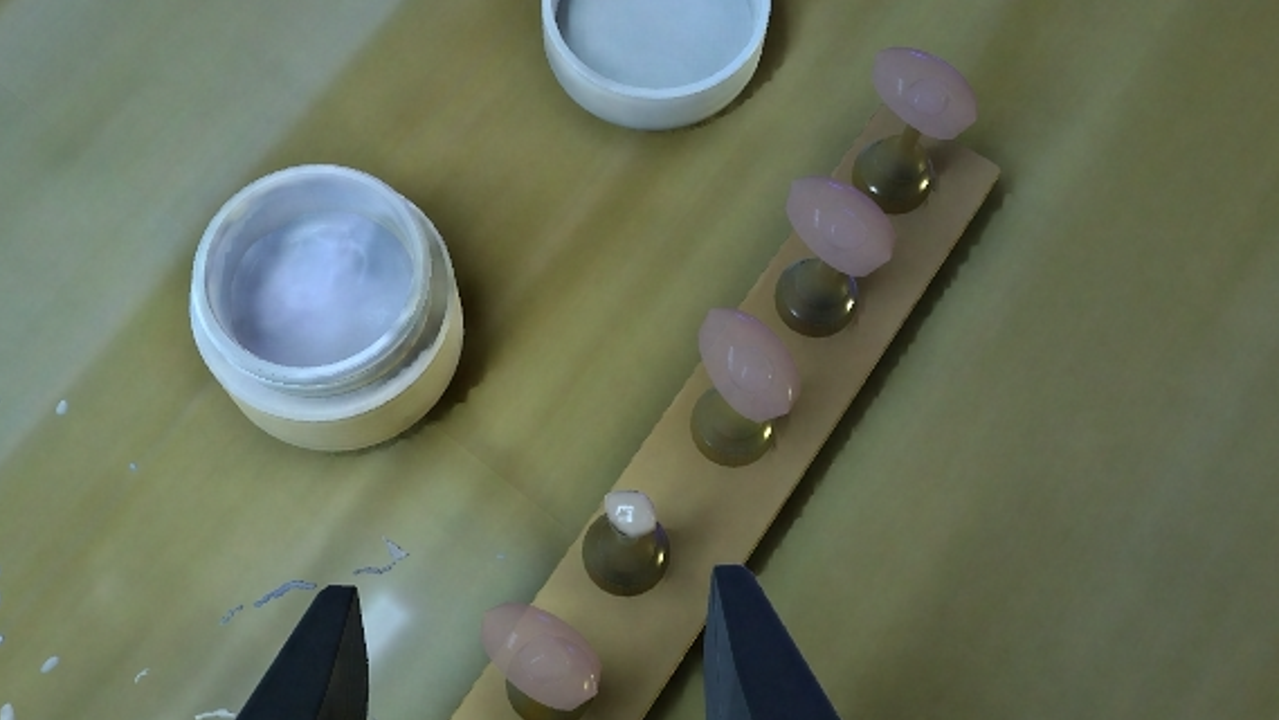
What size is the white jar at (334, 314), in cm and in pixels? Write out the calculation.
Physical span ≈ 3.8 cm
Opposite edges: (239, 191), (417, 420)
Apparent span = √((417 − 239)² + (420 − 191)²) = 290 px
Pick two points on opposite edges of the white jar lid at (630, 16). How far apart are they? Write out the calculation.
Physical span ≈ 3.3 cm
Opposite edges: (541, 16), (768, 16)
Apparent span = 768 − 541 = 227 px
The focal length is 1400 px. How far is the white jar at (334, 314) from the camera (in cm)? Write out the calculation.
Distance from the camera = focal length × physical span ÷ apparent span = 1400 × 3.8 ÷ 290 = 18.3 cm
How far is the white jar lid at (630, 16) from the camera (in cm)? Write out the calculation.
Distance from the camera = focal length × physical span ÷ apparent span = 1400 × 3.3 ÷ 227 = 20.4 cm
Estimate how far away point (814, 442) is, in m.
0.18
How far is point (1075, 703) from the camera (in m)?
0.18
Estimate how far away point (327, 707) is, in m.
0.11
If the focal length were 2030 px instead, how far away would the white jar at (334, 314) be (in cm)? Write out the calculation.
Distance from the camera = focal length × physical span ÷ apparent span = 2030 × 3.8 ÷ 290 = 26.6 cm
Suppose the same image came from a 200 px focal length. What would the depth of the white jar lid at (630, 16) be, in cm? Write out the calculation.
Distance from the camera = focal length × physical span ÷ apparent span = 200 × 3.3 ÷ 227 = 2.9 cm
